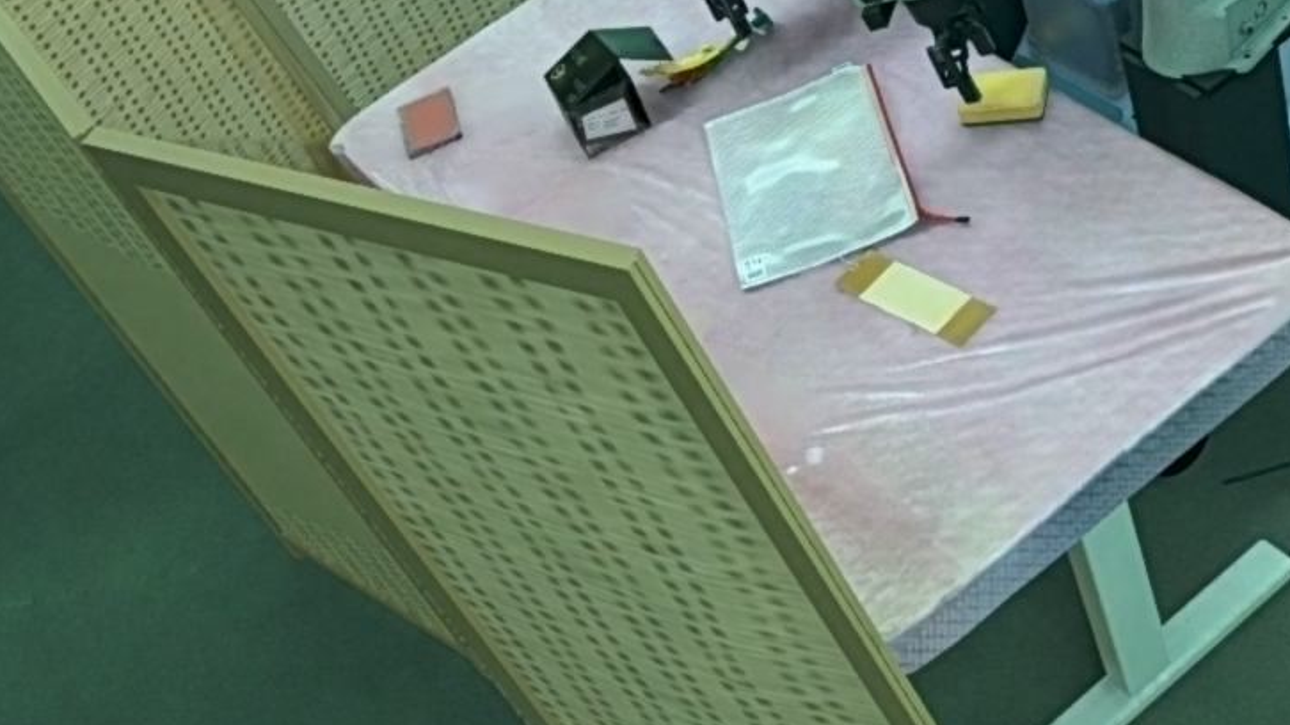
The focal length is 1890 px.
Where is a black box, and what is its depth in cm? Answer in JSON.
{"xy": [585, 98], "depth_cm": 268.6}
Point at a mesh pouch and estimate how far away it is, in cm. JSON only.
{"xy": [816, 134], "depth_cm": 250.7}
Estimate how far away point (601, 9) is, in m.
2.861
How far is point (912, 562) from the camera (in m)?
2.002
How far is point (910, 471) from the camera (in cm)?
208.5
